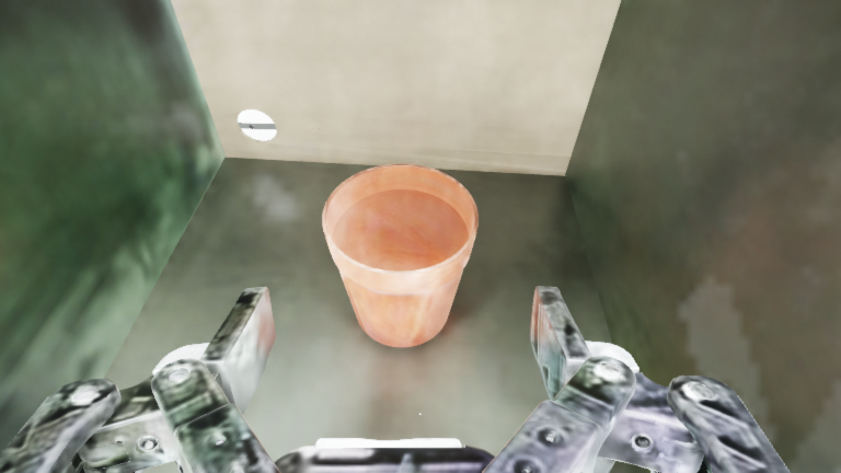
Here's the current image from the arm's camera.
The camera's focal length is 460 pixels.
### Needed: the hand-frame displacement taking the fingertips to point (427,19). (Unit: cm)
right: 1.1 centimeters, up: 8.9 centimeters, forward: 17.7 centimeters

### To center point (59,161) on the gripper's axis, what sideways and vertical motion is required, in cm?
left: 15.9 centimeters, up: 2.9 centimeters

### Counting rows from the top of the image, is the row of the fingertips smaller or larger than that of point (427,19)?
larger

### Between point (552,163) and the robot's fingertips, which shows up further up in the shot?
point (552,163)

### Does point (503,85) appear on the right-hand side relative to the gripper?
yep

